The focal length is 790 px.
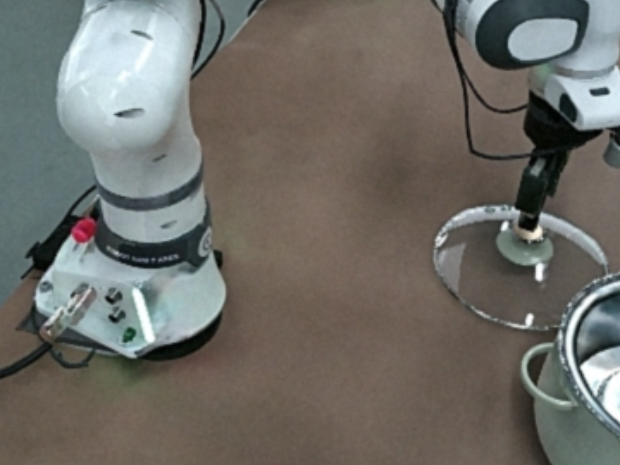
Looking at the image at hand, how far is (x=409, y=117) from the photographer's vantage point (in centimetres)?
129.0

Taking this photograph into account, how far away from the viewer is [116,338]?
90.0cm

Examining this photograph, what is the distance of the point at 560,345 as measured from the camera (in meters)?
0.77

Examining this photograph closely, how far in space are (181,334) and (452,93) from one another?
683mm

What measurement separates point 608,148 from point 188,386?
523 millimetres

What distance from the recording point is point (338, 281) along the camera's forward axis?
1020 millimetres

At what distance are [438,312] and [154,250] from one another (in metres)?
0.36

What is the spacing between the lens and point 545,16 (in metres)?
0.73

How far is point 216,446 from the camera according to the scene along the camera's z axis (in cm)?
84.7

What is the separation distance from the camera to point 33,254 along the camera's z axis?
99.1 centimetres

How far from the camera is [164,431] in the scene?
0.86 m

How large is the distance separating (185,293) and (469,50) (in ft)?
2.70

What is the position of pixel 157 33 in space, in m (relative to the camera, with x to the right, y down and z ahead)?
(-0.132, -0.173, 0.673)

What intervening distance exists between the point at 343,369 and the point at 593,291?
0.29 m

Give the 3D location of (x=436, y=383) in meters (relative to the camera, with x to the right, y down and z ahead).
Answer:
(0.142, 0.167, 0.908)

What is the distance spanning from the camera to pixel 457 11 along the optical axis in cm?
78.8

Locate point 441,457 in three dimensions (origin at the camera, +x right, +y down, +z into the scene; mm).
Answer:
(136, 229, 841)
